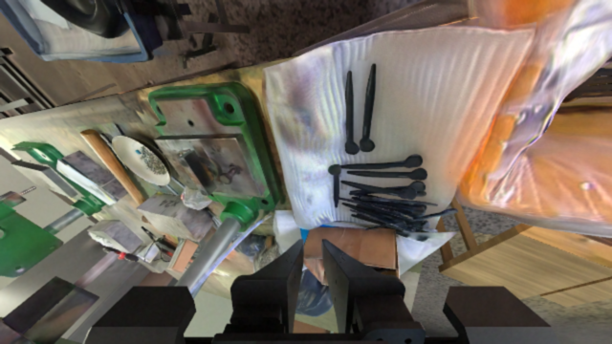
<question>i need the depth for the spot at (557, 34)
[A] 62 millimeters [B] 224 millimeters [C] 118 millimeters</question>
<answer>C</answer>
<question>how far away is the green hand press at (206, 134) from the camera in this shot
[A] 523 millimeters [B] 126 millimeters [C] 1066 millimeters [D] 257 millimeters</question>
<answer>D</answer>
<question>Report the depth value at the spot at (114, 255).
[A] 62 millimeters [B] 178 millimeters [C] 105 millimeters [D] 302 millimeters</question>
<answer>B</answer>
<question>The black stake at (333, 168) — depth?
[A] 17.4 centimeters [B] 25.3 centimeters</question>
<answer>B</answer>
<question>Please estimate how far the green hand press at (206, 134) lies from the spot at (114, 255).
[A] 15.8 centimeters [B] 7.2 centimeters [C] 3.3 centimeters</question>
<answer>A</answer>
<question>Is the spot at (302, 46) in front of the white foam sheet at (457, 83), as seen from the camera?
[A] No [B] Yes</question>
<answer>A</answer>
